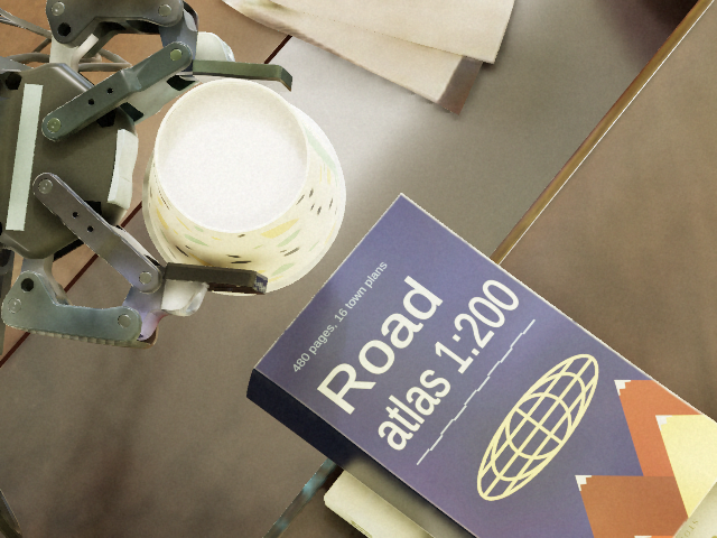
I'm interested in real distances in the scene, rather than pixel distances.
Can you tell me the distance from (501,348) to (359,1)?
0.456 m

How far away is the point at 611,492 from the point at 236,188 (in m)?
0.232

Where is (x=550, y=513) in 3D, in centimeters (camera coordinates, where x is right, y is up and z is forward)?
(8.4, -10.7, 94.1)

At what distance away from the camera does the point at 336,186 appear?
917mm

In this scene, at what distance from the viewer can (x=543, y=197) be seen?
105.6cm

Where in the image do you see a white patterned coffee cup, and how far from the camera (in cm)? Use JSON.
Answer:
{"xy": [275, 206], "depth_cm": 83.5}

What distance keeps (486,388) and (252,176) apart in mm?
181

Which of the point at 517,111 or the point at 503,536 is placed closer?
the point at 503,536

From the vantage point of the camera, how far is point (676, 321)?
1.030m

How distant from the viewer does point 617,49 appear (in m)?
1.365

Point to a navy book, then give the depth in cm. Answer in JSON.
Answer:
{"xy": [570, 451], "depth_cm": 95.2}

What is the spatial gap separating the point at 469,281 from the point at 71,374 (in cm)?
38.0

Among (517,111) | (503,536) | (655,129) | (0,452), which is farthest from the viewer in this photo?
(517,111)

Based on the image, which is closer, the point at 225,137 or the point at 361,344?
the point at 225,137

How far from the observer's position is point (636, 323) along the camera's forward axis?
1.030m

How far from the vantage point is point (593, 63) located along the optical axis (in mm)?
1361

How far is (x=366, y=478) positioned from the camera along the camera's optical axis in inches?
37.95

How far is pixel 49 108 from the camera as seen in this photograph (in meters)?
0.892

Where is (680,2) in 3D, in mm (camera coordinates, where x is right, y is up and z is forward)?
(205, 170, 1377)
